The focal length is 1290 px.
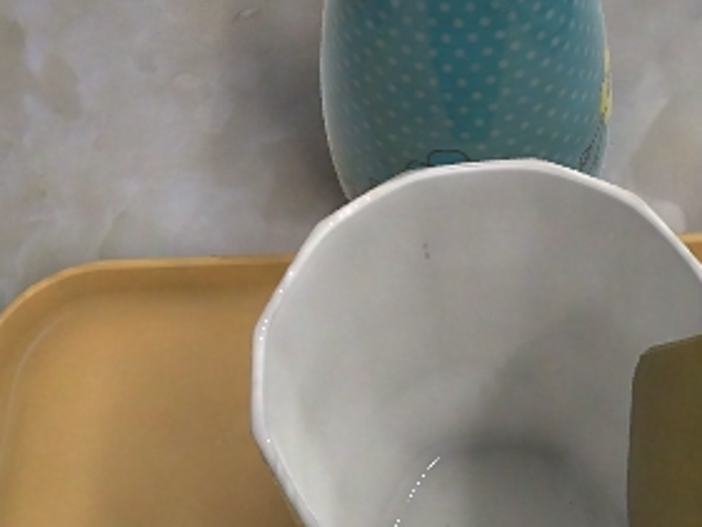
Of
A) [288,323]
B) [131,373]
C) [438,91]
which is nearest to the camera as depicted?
[288,323]

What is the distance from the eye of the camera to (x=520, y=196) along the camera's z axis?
246 millimetres

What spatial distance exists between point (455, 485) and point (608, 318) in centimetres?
7.0

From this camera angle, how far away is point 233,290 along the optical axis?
363 mm

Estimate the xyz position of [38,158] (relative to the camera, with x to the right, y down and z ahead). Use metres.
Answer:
(-0.097, -0.033, 0.402)

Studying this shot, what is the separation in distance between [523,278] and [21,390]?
0.515 feet

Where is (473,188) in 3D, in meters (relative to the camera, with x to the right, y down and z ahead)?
(0.023, -0.014, 0.245)

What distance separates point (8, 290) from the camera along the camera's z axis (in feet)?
1.241

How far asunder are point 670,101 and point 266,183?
124mm

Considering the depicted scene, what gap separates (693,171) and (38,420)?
0.648 feet

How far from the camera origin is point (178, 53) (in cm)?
41.8

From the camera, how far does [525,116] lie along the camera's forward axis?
31.8 centimetres

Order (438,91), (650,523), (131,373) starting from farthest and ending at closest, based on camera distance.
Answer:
(131,373) → (438,91) → (650,523)

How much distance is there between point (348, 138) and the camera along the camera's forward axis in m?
0.344

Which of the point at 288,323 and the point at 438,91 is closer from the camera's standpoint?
the point at 288,323

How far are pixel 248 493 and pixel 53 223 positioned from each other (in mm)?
109

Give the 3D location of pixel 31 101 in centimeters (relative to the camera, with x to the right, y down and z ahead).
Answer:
(-10.3, -5.2, 41.5)

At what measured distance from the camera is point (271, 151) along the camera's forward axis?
0.394m

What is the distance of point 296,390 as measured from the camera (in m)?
0.250

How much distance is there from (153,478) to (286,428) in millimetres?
111

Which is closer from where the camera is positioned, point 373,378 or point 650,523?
point 650,523

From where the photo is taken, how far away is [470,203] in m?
0.248
